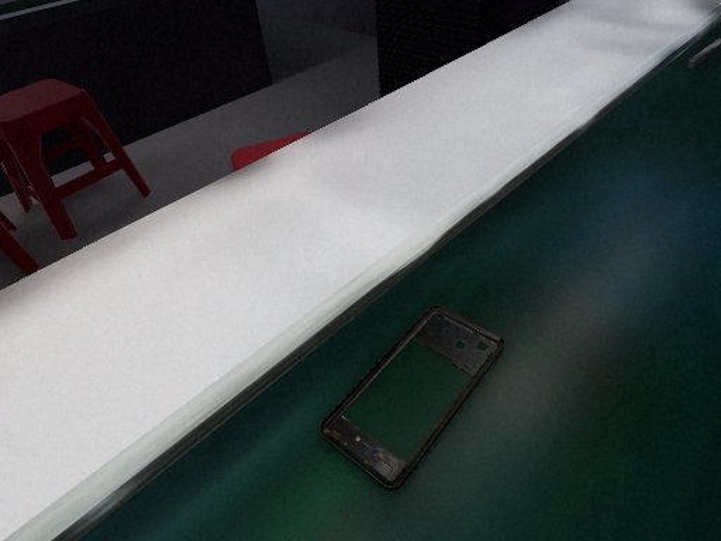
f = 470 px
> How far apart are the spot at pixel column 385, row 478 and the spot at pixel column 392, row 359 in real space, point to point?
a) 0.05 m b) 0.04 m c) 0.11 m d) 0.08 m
c)
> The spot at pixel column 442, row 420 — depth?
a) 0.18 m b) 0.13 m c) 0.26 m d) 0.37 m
d)
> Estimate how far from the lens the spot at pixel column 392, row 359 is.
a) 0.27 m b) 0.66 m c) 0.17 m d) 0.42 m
d)
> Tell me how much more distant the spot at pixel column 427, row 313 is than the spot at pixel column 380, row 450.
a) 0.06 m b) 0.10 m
b)
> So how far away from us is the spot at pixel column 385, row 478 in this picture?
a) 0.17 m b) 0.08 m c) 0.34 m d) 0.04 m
c)
